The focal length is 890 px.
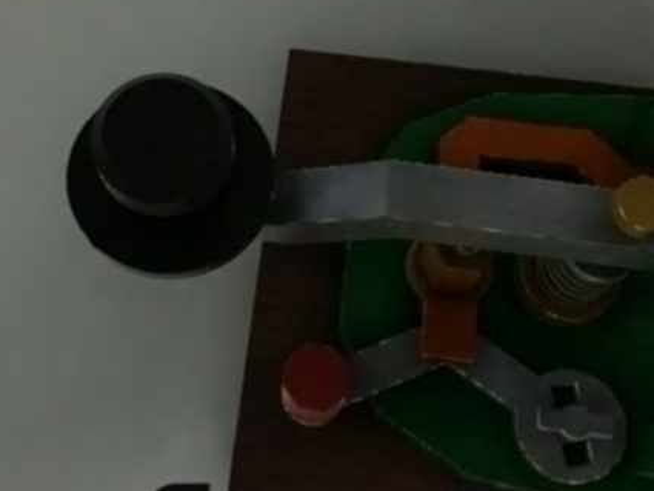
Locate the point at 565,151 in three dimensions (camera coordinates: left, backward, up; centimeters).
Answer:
(-5.8, -22.1, 2.3)

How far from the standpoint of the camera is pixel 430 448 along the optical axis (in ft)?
0.665

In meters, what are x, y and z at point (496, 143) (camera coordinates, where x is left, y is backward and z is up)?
(-0.042, -0.221, 0.025)

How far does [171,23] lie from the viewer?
0.272m

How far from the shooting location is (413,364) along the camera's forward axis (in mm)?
204

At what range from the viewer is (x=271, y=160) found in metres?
0.180

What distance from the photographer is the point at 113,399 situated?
0.781ft

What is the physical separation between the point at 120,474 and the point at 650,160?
15.7cm

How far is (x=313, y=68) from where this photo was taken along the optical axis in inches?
9.37

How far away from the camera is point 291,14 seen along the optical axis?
10.83 inches

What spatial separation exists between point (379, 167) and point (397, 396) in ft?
0.193

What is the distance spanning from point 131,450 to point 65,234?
64 millimetres

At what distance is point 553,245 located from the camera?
0.576 ft
